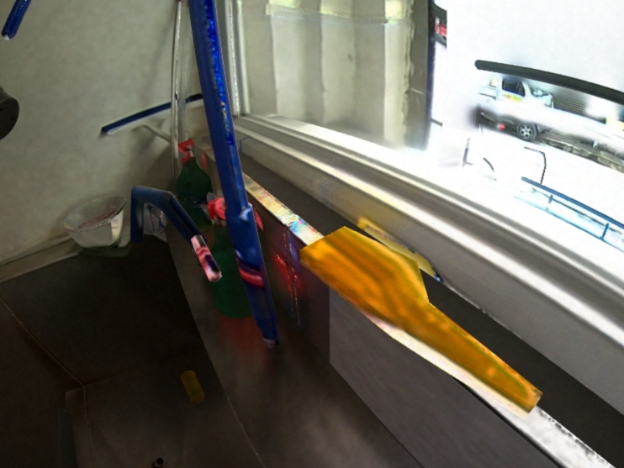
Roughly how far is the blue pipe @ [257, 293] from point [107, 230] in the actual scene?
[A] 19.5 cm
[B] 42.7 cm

[B]

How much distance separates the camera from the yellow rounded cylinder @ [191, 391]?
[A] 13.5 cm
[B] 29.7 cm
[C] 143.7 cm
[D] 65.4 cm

[D]

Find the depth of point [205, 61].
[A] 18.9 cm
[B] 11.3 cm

[A]

